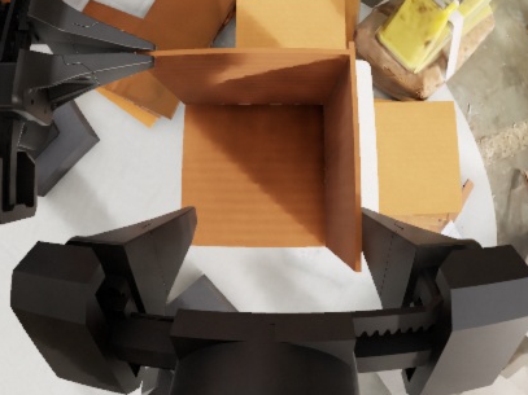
Operator: Is the point at column 323, row 66 inside 70 millimeters of the manipulator's finger tips?
Robot: No.
Operator: Horizontal and vertical move so the jaws point at the yellow tape dispenser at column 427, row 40, in millimeters? Tell me briefly.
Robot: Jog 171 millimeters right and 78 millimeters up.
Operator: The point at column 254, row 306 sideways from the fingers: how far, in millimeters? Tell me briefly.
Robot: Roughly 40 millimeters left.
Operator: does the tool need to go right to center on the point at column 248, row 264
Robot: No.
Operator: How far must you still advance to be level with the yellow tape dispenser, in millimeters? Tell me briefly.
Robot: 243 millimeters more.
